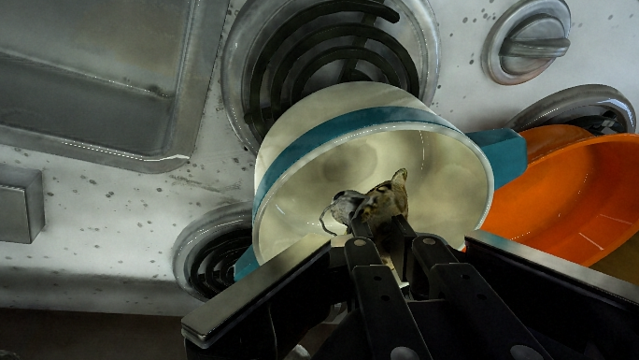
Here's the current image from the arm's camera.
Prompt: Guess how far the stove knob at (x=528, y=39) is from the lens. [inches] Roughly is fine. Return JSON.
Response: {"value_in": 7}

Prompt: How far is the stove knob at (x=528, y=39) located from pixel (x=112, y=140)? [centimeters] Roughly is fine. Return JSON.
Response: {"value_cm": 26}

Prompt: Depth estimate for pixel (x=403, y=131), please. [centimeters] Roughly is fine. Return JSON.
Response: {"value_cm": 19}

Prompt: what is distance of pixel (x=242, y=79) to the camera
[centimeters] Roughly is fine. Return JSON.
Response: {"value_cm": 17}

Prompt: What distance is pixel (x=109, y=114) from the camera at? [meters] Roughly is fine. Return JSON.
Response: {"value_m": 0.20}

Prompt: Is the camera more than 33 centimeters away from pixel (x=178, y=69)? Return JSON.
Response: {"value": false}

